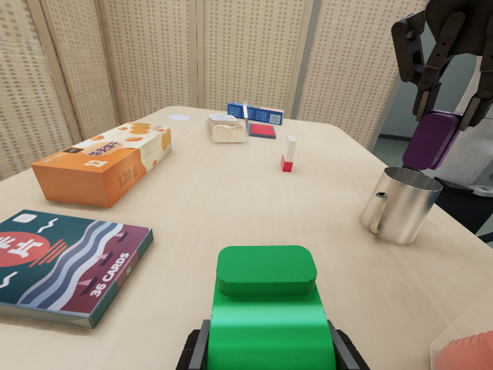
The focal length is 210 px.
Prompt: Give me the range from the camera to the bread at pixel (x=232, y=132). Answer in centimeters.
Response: Somewhere near 54.3 centimeters.

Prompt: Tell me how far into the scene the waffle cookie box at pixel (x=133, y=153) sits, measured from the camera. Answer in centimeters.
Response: Roughly 32.1 centimeters.

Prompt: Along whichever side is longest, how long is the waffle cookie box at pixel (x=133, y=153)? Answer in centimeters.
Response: Estimated 22.3 centimeters.

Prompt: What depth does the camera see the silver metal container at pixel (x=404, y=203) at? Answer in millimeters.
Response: It's 258 millimeters away.

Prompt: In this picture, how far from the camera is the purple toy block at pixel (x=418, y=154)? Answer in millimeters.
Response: Close to 242 millimeters.

